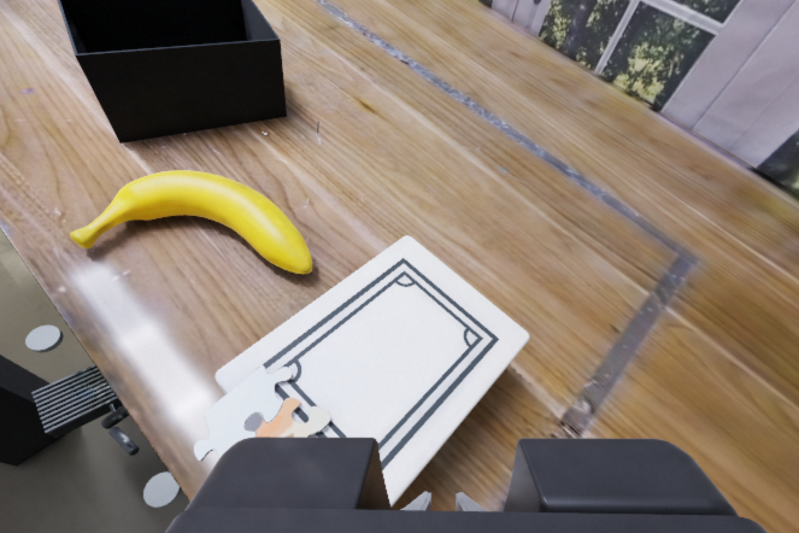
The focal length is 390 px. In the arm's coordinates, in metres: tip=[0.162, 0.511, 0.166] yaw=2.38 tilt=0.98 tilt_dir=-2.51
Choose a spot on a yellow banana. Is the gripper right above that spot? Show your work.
Yellow banana: pixel (263, 233)
Going straight down, the gripper lands at: (397, 516)
Gap right in the picture ≈ -0.116 m
Gap up in the picture ≈ 0.188 m
Picture right, in the arm's axes = (cos(yaw), sin(yaw)) = (cos(2.38), sin(2.38)) = (-0.724, 0.690)
Picture up, in the arm's axes = (-sin(yaw), cos(yaw)) = (-0.690, -0.724)
Move = gap right · picture right + gap up · picture up = -0.116 · (-0.724, 0.690) + 0.188 · (-0.690, -0.724) = (-0.046, -0.216) m
Goal = tip + move = (0.162, 0.511) + (-0.046, -0.216) = (0.116, 0.295) m
Length of the move = √((-0.046)² + (-0.216)²) = 0.221 m
Lined up (within 0.02 m)? 0.221 ≥ 0.02, so no
